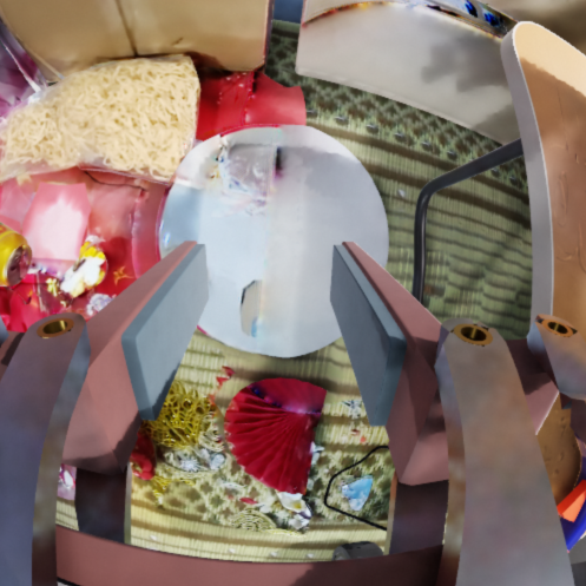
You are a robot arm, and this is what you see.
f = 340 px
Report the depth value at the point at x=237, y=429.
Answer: 36.3 cm
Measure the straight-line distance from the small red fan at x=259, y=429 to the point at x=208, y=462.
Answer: 9.0 cm
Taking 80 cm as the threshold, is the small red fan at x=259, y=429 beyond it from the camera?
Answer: No
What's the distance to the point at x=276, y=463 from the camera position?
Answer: 36.8 cm
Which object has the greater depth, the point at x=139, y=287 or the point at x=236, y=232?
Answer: The point at x=236, y=232
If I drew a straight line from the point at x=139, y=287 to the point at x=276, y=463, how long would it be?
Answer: 36.5 cm
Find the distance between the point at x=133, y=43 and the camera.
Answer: 29.9 cm
